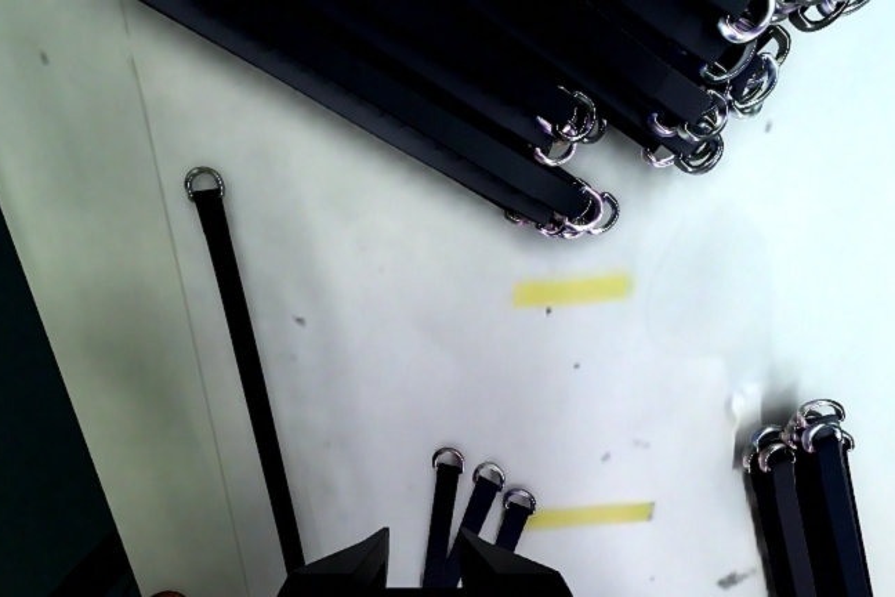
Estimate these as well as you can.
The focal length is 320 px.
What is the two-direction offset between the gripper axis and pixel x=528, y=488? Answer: You'd move 82 millimetres right and 20 millimetres down.
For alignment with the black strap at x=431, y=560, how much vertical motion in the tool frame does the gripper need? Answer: Nudge it 82 millimetres down.
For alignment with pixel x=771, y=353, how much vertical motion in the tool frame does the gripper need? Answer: Nudge it 87 millimetres up.
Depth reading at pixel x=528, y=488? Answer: 248 millimetres or so.
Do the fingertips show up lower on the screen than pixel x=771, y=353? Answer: Yes.
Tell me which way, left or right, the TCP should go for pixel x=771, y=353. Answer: right
